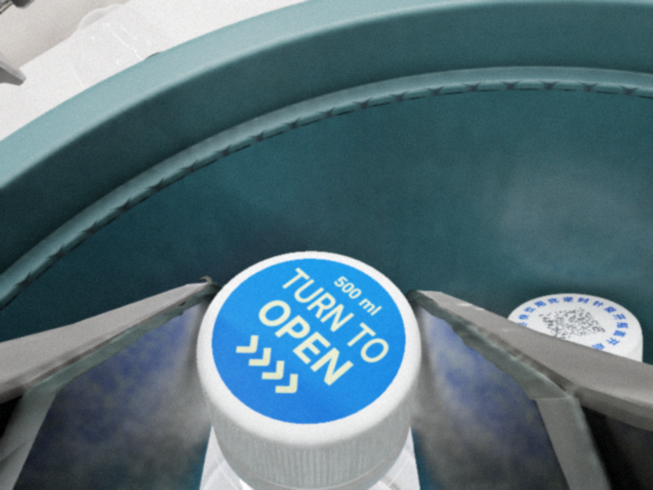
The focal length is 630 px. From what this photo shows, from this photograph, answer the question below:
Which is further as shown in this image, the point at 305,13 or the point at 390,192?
the point at 390,192

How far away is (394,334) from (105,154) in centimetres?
5.7

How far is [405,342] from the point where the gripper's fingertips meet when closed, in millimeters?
23

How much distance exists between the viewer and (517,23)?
10.6 cm

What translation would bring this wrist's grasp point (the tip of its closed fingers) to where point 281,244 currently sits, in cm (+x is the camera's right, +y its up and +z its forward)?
(-0.7, 0.5, 3.8)

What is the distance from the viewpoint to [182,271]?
0.127m

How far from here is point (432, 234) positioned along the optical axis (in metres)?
0.148

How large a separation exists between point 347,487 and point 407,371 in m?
0.020

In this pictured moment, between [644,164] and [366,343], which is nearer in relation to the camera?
[366,343]

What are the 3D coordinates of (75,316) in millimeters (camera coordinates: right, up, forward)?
(-45, -13, 114)

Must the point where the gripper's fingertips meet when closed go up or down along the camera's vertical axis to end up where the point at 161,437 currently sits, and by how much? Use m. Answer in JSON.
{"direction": "down", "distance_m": 0.017}

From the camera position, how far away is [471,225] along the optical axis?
145 mm

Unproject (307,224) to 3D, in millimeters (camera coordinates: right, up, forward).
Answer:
(-4, 4, 135)

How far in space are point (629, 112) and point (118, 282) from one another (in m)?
0.097

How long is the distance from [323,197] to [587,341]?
0.217ft

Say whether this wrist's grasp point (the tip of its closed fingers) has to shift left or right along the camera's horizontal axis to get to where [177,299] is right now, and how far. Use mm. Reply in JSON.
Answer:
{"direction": "left", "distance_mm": 17}

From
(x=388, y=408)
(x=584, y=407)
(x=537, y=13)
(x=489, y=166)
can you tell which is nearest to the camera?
(x=584, y=407)

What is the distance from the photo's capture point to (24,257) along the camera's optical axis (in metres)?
0.105

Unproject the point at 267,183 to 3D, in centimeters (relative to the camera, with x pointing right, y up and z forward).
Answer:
(-1.1, 1.2, 12.1)

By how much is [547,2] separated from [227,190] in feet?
0.209

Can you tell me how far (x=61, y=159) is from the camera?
0.099 meters

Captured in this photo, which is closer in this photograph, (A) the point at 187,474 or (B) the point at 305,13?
(A) the point at 187,474

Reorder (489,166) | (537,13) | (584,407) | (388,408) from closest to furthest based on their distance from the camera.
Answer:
(584,407)
(388,408)
(537,13)
(489,166)

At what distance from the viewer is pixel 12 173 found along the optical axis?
0.095 meters

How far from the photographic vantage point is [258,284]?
88 mm

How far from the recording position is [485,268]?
15.9 centimetres

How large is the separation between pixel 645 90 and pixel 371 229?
0.061 metres
